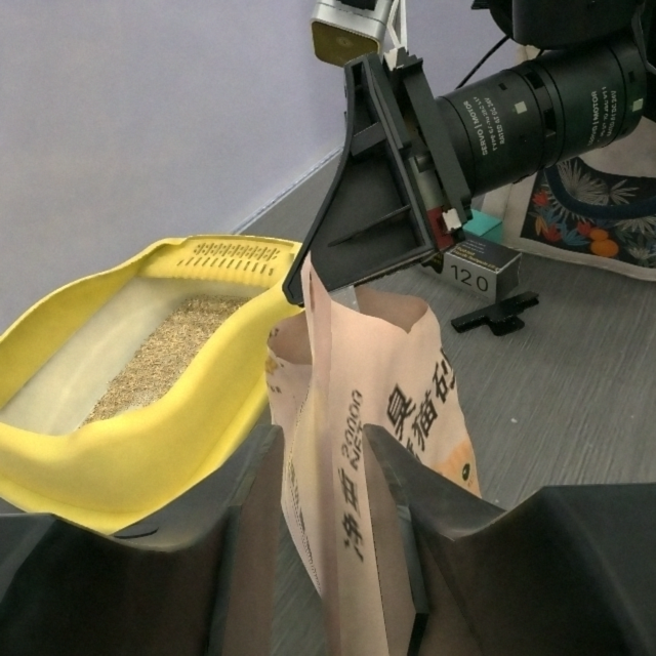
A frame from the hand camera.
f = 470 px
Q1. Range to the black plastic clip near (508,320), in meters? Use a full sentence.
A1. In this image, the depth of the black plastic clip near (508,320) is roughly 0.517 metres.

Q2. distance from camera to pixel (586,256), in meters? Use a full sentence.
A2. Pixel (586,256) lies at roughly 0.550 metres from the camera.

Q3. how far apart the black plastic clip near (508,320) and pixel (174,338)
In meters, please. Use a full sentence.
A3. Measured point to point, the black plastic clip near (508,320) and pixel (174,338) are 0.408 metres apart.

Q4. At what distance from the camera does pixel (295,270) appear, in meters? Use a full sentence.
A4. The picture puts pixel (295,270) at a depth of 0.247 metres.

